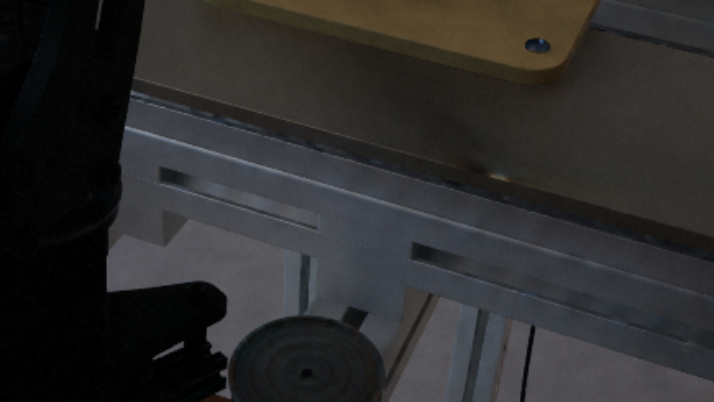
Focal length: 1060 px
[request] From this vantage point, how far off is the can located at (294, 399) (m)?
[reply] 0.282
[request] Is the surface at (576, 204) farther from the camera than the surface at (476, 253), or is it the other way around?
[reply] surface at (476, 253)
[request] Are the camera and the surface at (567, 171) separated by more than 0.2 meters?
[reply] Yep.
[request] Measure the can located at (294, 399) to the surface at (51, 77), straight line. I need it in m.
[reply] 0.145
[request] Estimate the camera's range to the surface at (30, 181). I need it in m.
[reply] 0.158
